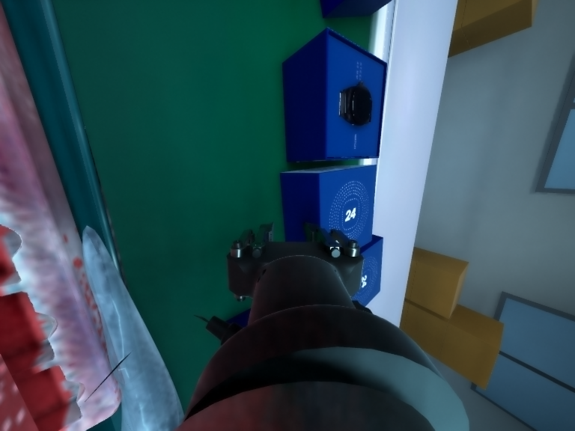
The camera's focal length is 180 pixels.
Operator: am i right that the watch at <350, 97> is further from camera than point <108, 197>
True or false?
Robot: true
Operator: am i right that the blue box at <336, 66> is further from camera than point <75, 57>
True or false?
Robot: true
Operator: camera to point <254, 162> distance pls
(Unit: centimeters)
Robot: It's 23.2 cm away.
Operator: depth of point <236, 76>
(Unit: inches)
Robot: It's about 7.8 in away.
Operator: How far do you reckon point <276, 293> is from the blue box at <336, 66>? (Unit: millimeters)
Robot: 231 mm
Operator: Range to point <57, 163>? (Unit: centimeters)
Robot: It's roughly 13.9 cm from the lens.
